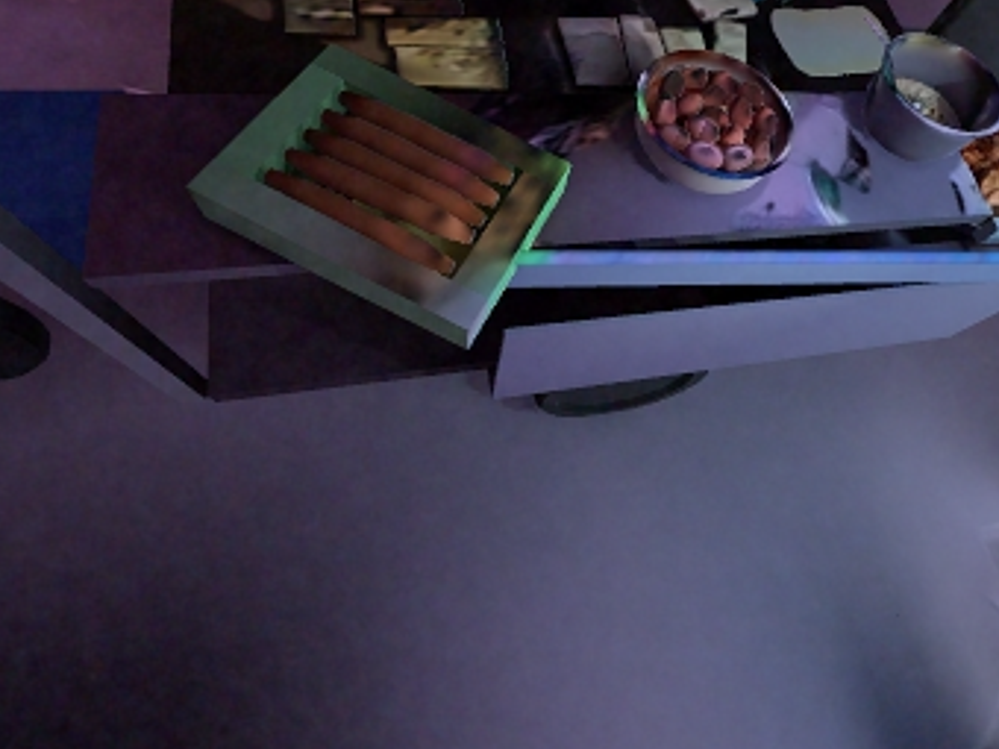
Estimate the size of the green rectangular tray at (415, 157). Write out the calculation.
Actual size ≈ 38.3 cm
Edges: (252, 120), (516, 256)
Size in the image = √((516 − 252)² + (256 − 120)²) = 297 px
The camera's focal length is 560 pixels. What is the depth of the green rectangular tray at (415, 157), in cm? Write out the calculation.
Distance = focal length × actual size ÷ size in the image = 560 × 38.3 ÷ 297 = 72.2 cm
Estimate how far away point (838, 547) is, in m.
1.880
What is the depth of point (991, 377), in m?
2.270
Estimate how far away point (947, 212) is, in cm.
98.8
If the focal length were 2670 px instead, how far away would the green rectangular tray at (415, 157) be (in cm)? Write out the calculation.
Distance = focal length × actual size ÷ size in the image = 2670 × 38.3 ÷ 297 = 344.3 cm
